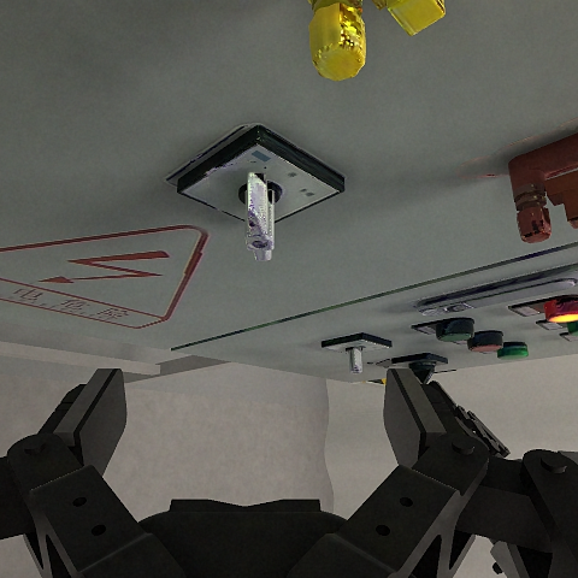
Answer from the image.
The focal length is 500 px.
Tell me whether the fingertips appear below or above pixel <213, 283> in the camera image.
below
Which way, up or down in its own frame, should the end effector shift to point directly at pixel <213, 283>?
down
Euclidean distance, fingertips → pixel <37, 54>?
121 mm
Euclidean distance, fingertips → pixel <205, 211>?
101 mm
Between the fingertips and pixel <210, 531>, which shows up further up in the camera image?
the fingertips
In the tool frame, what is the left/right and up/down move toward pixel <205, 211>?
left by 26 mm and up by 44 mm
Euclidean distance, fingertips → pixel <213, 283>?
173 mm
